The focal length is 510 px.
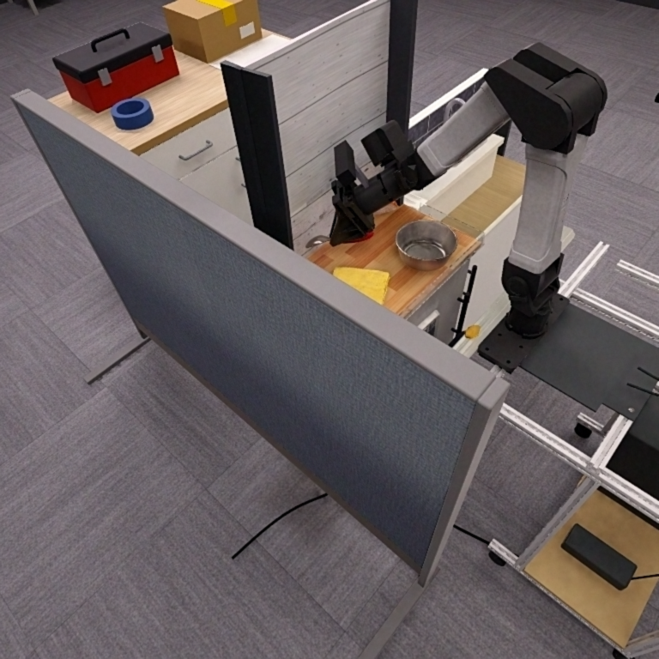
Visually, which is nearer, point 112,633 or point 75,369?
point 112,633

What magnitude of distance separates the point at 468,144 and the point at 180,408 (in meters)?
1.155

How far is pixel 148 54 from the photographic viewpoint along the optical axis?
149.6cm

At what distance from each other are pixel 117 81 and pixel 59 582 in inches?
53.05

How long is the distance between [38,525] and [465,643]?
1.099m

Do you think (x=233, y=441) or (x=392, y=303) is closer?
(x=392, y=303)

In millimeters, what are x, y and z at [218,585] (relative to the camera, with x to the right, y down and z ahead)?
(-266, 614, 1232)

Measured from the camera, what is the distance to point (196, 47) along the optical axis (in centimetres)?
163.6

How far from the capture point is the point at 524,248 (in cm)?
75.8

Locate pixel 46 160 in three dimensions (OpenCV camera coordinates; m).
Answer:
(-0.649, -0.389, 1.180)

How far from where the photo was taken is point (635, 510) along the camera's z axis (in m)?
1.185

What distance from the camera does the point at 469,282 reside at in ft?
4.223

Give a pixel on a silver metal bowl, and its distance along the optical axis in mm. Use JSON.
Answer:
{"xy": [413, 244], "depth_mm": 1067}

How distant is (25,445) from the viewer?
58.91 inches

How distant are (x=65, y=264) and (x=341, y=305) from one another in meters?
1.690

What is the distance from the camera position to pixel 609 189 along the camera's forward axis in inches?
82.44

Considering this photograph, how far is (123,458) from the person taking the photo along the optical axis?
1454mm
